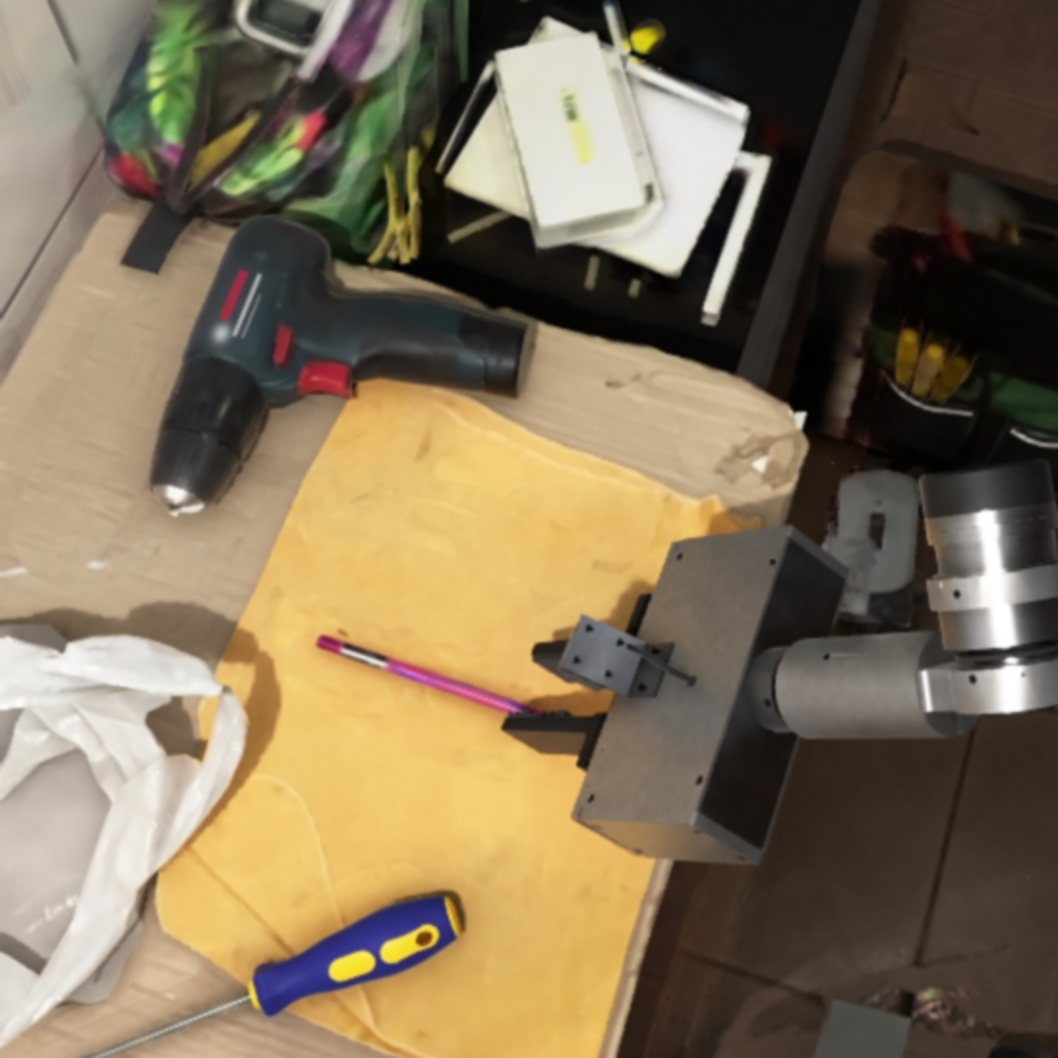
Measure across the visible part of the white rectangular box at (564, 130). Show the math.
Physical size ≈ 7.6 cm
Endpoints: (518, 143), (620, 116)
Size in pixels = sqrt((620 - 518)^2 + (143 - 116)^2) = 106 px
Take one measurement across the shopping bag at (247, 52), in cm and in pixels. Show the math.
Physical size ≈ 17.0 cm
Endpoints: (147, 22), (404, 99)
Size in pixels = sqrt((404 - 147)^2 + (99 - 22)^2) = 268 px
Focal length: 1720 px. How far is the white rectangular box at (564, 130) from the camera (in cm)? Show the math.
Depth = focal length * physical size / size in pixels = 1720 * 7.6 / 106 = 123.3 cm
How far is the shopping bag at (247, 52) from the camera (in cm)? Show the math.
Depth = focal length * physical size / size in pixels = 1720 * 17.0 / 268 = 109.1 cm
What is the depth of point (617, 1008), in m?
0.858
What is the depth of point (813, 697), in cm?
70.9
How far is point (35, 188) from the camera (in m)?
1.004
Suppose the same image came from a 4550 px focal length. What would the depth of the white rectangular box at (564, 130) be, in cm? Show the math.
Depth = focal length * physical size / size in pixels = 4550 * 7.6 / 106 = 326.2 cm
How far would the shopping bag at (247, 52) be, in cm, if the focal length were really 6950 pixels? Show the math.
Depth = focal length * physical size / size in pixels = 6950 * 17.0 / 268 = 440.9 cm
